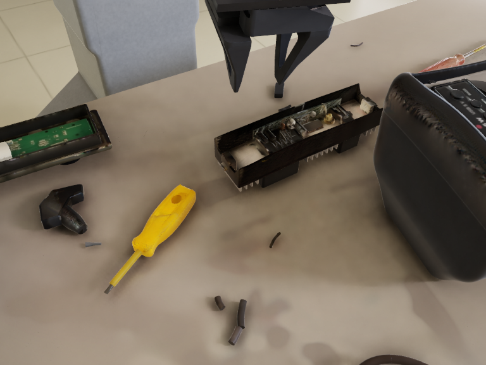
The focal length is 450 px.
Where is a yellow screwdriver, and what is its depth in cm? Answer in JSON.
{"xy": [164, 223], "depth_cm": 37.0}
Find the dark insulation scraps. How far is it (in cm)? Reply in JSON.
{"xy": [241, 306], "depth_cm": 33.6}
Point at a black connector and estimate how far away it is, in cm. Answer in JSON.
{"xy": [61, 198], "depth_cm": 38.8}
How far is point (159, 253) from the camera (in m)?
0.372
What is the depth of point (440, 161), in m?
0.298
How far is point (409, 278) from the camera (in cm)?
36.2
